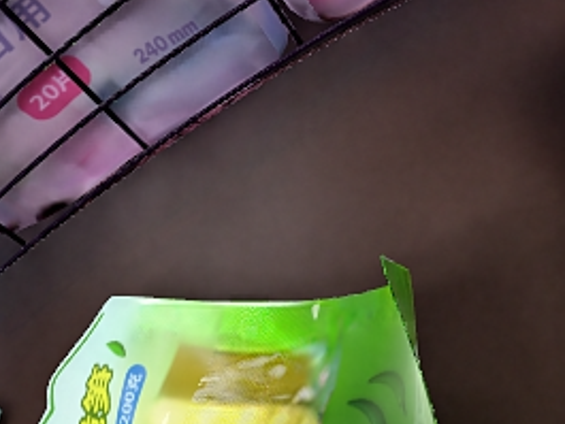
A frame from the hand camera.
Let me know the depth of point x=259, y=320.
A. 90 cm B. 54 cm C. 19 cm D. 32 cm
C. 19 cm
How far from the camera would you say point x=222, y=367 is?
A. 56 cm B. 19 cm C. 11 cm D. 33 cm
B. 19 cm
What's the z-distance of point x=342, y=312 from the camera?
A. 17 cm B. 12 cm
A. 17 cm
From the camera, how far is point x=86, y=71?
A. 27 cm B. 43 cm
A. 27 cm
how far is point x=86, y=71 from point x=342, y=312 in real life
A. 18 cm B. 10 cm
A. 18 cm
